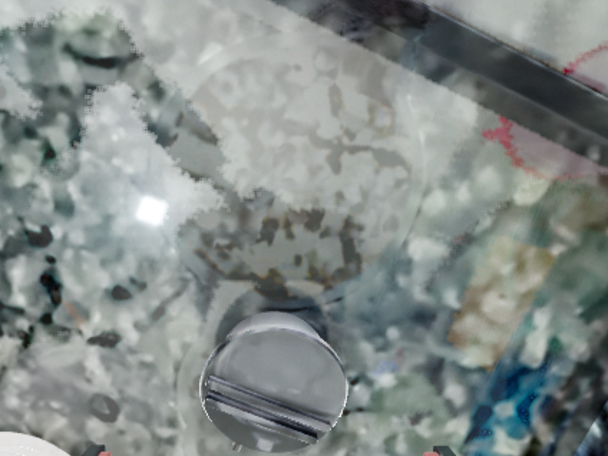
The surface at [207, 177] is at a depth of 125 millimetres.
In this photo, of the surface at [501, 56] and the surface at [469, 306], the more distant one is the surface at [469, 306].
The picture puts the surface at [578, 376] at a depth of 154 millimetres.
